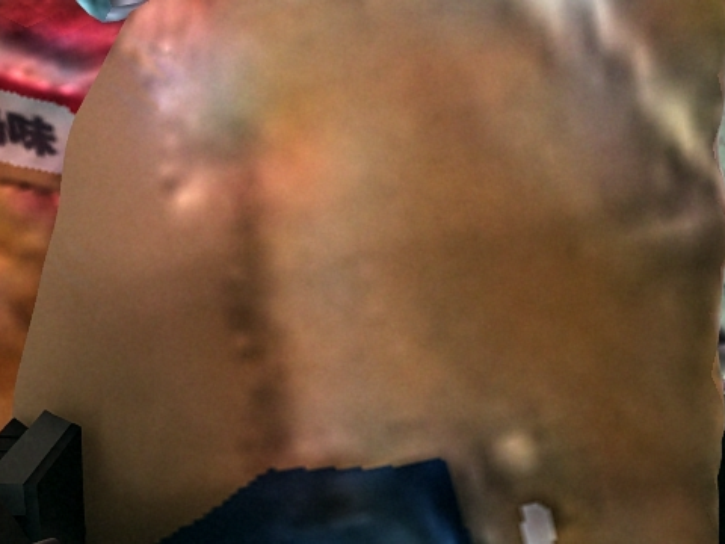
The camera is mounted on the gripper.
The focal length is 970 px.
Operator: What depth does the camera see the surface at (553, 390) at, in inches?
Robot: 4.7 inches
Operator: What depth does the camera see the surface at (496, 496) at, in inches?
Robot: 4.8 inches
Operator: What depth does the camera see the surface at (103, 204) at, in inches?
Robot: 4.8 inches
